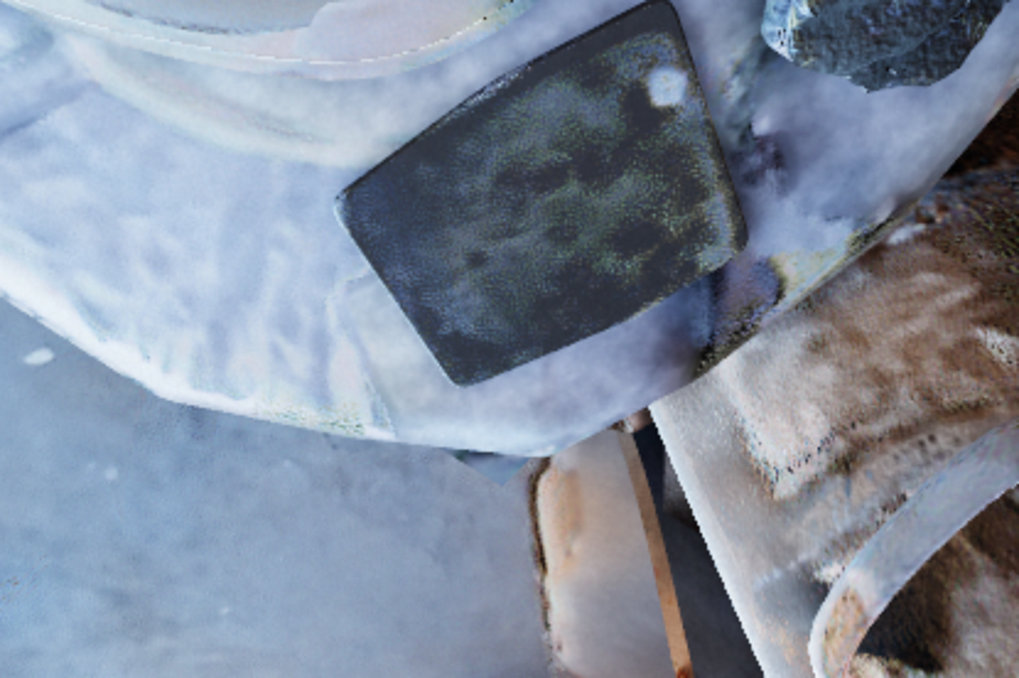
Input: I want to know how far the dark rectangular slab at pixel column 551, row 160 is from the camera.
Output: ~41.0 cm
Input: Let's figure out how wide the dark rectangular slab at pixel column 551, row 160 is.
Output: ~14.7 cm
